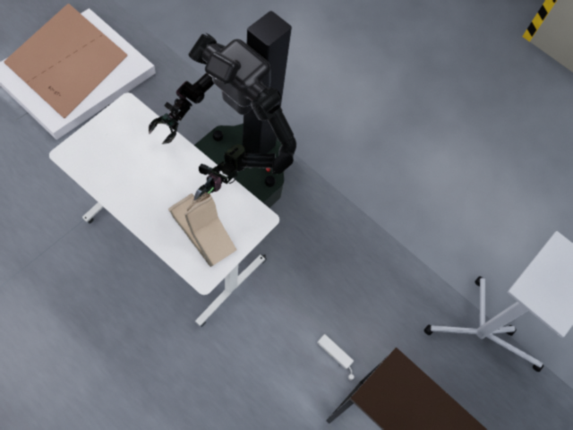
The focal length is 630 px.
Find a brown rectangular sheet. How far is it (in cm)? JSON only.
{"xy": [79, 77], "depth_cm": 447.5}
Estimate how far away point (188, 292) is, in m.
4.018
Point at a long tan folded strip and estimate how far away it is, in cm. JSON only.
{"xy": [209, 246], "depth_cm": 324.3}
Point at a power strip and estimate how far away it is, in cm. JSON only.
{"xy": [335, 350], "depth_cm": 390.5}
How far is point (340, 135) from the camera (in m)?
4.583
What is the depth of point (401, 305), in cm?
410.0
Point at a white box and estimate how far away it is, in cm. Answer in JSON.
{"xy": [141, 70], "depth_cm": 455.4}
